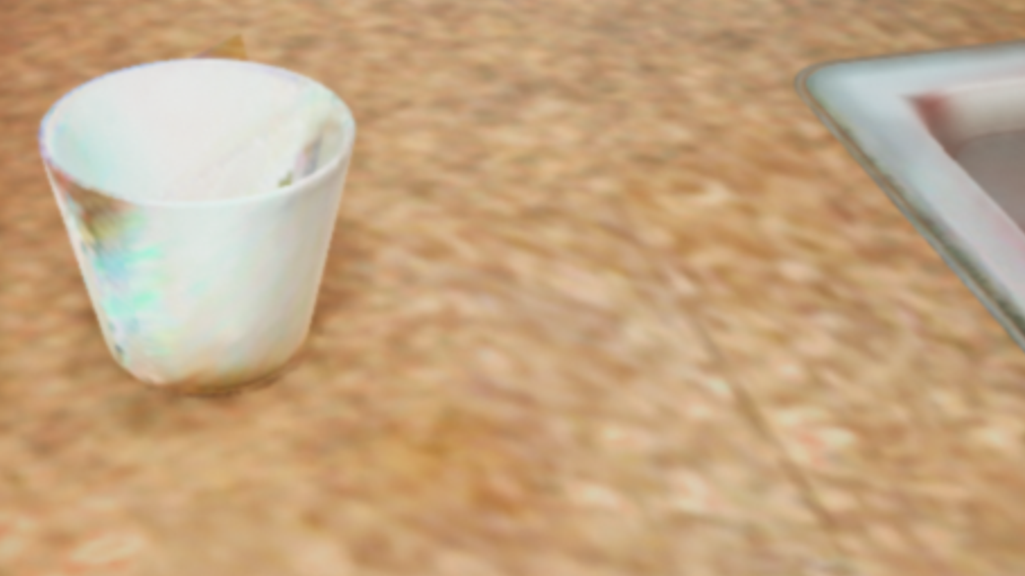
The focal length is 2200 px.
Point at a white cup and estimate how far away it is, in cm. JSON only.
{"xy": [202, 267], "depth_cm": 39.5}
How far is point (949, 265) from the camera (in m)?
0.467
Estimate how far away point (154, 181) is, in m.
0.438
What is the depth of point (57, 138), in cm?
41.3
